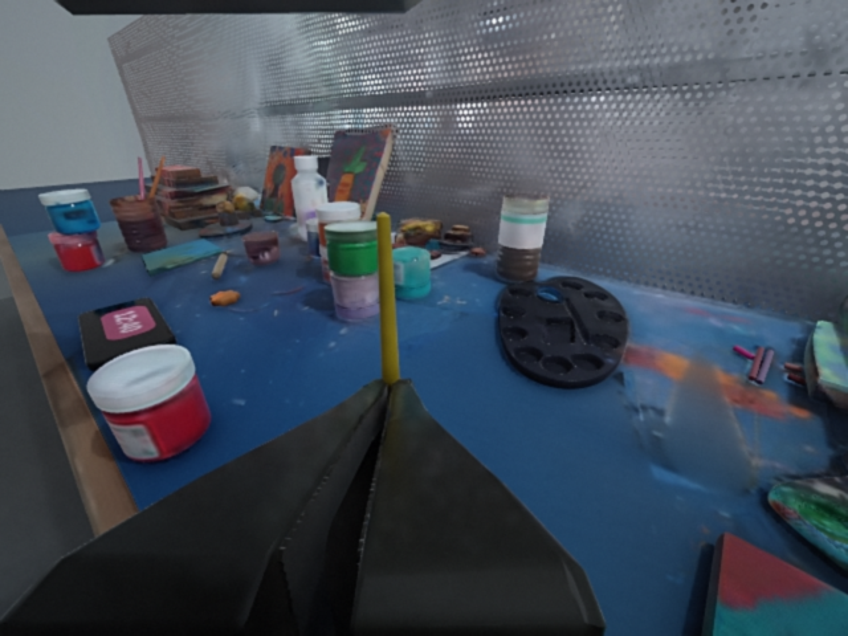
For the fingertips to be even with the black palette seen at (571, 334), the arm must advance twenty-six centimetres.
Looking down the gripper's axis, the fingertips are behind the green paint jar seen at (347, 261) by thirty centimetres.
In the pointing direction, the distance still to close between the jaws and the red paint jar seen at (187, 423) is eleven centimetres.
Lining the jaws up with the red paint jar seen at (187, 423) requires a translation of fifteen centimetres left and ten centimetres down.
